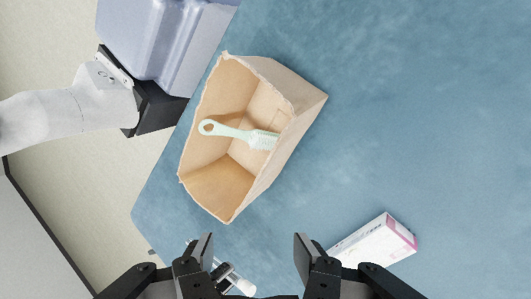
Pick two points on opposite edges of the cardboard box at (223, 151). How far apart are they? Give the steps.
Real size: about 27.2 cm
Edges: (193, 199), (281, 64)
Apparent size = sqrt((281 - 193)^2 + (199 - 64)^2) = 161 px
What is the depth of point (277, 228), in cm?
55.4
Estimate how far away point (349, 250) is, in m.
0.424
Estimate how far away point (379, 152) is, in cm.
37.9
